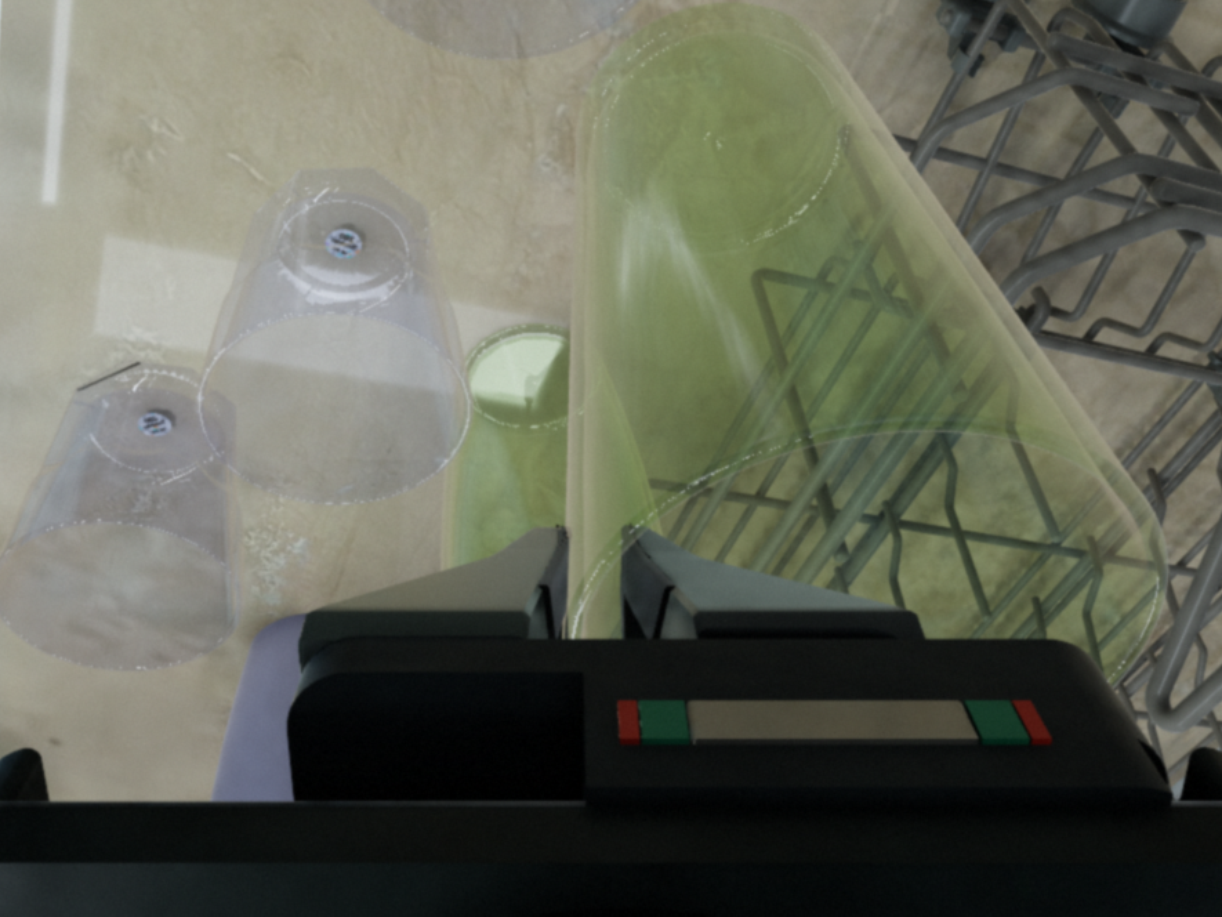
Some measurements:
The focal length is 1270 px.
breadth of the clear cup at x=282, y=399: 76 millimetres
depth to the clear cup at x=282, y=399: 427 millimetres
the grey wire dish rack at x=1112, y=60 depth estimate: 338 millimetres
object length the clear cup at x=282, y=399: 108 millimetres
